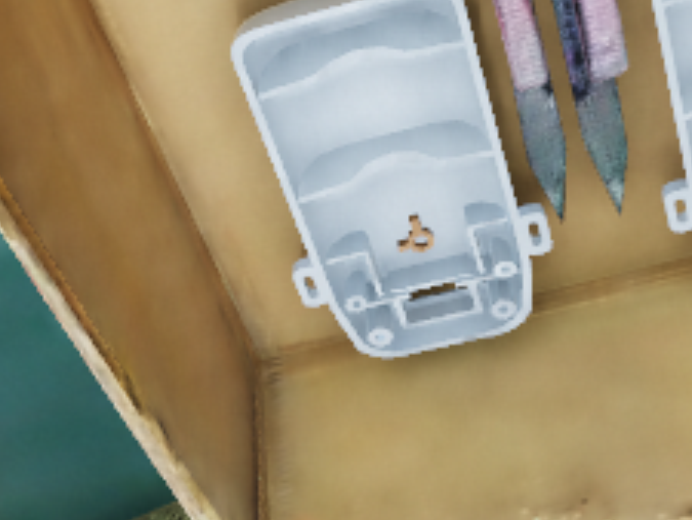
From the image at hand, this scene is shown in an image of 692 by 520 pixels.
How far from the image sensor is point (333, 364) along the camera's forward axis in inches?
13.43

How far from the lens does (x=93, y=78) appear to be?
278 millimetres

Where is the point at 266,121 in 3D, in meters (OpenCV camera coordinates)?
(-0.015, -0.026, 0.289)

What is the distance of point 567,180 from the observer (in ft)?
1.041

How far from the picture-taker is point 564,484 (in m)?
0.304

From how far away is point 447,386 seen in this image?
0.328 m

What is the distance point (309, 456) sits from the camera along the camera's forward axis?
0.326 metres

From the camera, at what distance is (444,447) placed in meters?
0.318

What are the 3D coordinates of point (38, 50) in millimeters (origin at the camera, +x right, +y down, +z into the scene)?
(-52, -35, 257)

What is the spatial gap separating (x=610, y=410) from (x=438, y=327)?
42 millimetres

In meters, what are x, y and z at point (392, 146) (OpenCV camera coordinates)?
(0.009, -0.022, 0.304)

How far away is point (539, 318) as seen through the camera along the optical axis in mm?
333

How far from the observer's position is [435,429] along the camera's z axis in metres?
0.322
